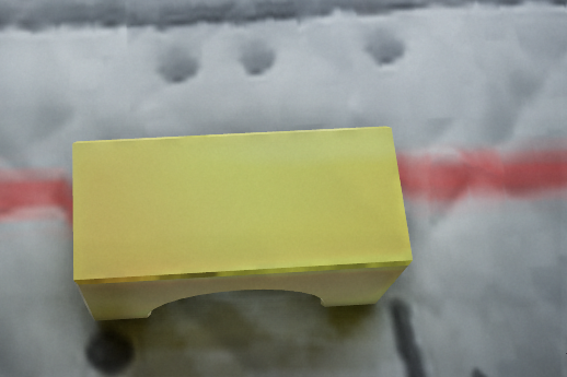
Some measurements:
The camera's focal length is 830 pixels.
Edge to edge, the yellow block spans 3 centimeters.
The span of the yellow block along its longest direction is 6 centimeters.
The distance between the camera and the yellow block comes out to 14 centimeters.
